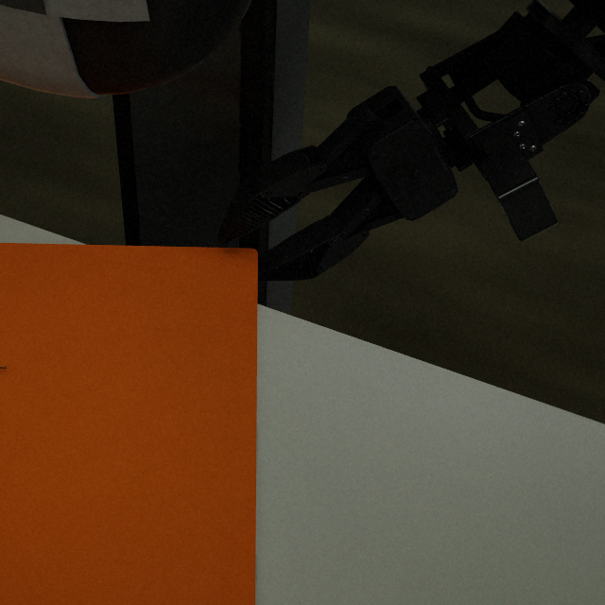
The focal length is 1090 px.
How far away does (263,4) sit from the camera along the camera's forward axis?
0.814 metres

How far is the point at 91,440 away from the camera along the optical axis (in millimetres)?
700

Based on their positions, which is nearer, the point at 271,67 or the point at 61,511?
the point at 61,511

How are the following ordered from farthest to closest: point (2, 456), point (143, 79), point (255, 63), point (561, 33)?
point (255, 63)
point (561, 33)
point (2, 456)
point (143, 79)

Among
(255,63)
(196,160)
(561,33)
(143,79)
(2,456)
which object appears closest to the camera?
(143,79)

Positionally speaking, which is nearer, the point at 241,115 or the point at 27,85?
the point at 27,85

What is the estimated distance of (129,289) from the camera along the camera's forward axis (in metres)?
0.796

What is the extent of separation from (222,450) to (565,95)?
0.331m

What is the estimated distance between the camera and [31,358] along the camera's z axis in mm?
745

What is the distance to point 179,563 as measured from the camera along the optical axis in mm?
641

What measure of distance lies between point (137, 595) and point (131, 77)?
296 millimetres

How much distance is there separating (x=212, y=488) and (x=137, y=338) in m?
0.136

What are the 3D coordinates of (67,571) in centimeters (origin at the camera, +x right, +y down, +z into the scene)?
(-13.6, 15.6, 63.4)

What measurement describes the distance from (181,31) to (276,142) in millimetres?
329

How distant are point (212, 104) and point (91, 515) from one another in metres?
0.378

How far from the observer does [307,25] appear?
0.906 m

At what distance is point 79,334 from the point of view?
76.3 cm

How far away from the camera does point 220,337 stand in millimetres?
768

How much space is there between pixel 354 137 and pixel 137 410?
0.802 ft

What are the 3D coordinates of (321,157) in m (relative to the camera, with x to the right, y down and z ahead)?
(0.014, -0.104, 0.782)

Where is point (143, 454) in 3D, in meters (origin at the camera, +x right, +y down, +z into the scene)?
(-0.101, 0.097, 0.695)

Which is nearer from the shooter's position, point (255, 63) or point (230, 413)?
point (230, 413)

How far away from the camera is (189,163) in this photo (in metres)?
0.950
